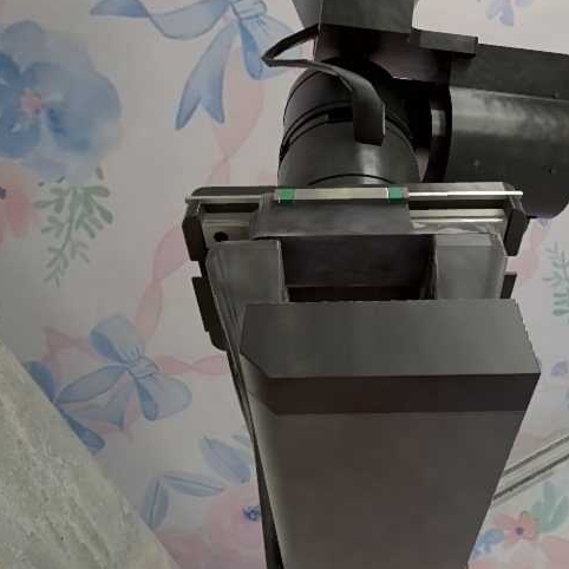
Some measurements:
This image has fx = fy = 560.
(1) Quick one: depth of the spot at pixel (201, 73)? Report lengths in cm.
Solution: 55.3 cm
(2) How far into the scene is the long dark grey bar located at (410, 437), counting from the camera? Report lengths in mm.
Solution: 72 mm
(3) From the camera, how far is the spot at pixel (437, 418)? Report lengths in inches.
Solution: 2.7 in
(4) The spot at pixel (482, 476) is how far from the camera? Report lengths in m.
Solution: 0.079 m
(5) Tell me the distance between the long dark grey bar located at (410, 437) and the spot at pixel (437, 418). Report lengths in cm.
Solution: 0.5 cm
